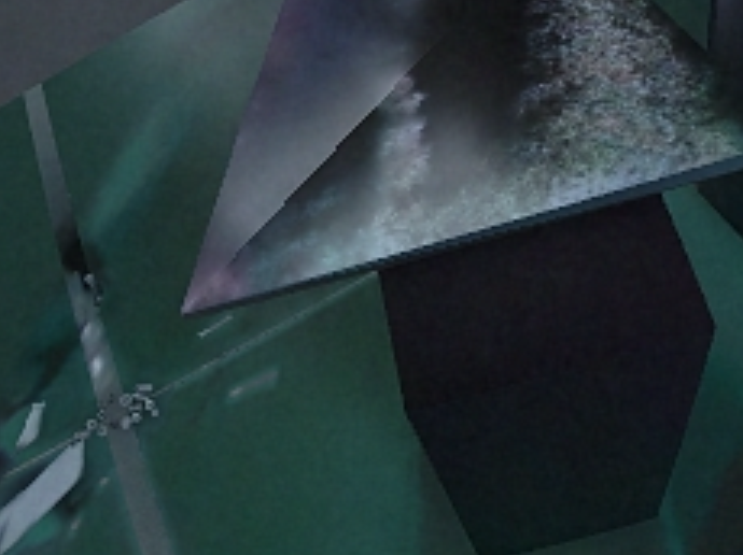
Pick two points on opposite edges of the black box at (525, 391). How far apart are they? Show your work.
Actual span ≈ 16.9 cm
Opposite edges: (410, 423), (713, 340)
Apparent span = √((713 - 410)² + (423 - 340)²) = 314 px
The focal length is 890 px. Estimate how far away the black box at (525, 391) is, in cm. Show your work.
Depth = focal length · actual span / apparent span = 890 · 16.9 / 314 = 47.9 cm
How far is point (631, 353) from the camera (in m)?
0.44
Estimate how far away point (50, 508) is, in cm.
88.8
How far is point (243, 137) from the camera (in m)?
0.58
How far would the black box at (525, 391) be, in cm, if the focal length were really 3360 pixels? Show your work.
Depth = focal length · actual span / apparent span = 3360 · 16.9 / 314 = 180.8 cm
